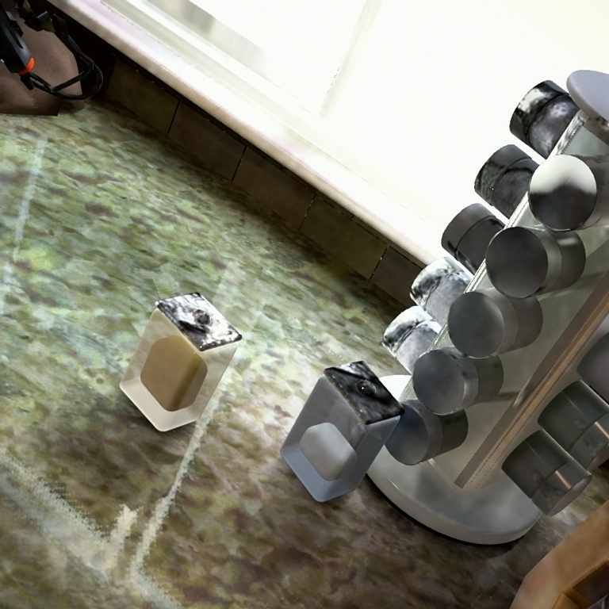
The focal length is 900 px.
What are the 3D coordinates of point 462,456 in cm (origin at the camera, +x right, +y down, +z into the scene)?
(12.5, 12.0, 70.8)

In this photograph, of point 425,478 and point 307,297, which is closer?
point 425,478

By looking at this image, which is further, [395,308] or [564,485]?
[395,308]

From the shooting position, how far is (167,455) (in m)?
0.665

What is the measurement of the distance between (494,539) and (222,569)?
0.772 ft

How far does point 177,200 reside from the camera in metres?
0.951

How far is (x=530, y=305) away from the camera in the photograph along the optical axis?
63.2cm

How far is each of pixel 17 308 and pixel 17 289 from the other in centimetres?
2.5

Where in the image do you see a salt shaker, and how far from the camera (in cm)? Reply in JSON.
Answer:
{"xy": [324, 427], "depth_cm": 66.8}

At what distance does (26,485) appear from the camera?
595mm

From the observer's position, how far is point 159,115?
41.29 inches

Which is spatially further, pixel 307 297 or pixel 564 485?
pixel 307 297

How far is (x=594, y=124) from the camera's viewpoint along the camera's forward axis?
0.594 metres

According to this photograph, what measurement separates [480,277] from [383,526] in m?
0.206

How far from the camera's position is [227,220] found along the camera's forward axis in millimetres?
959

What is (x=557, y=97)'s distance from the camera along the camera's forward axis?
65.5cm

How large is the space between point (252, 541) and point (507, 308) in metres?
0.241

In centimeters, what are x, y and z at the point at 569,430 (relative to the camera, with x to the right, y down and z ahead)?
(19.7, 9.4, 66.7)
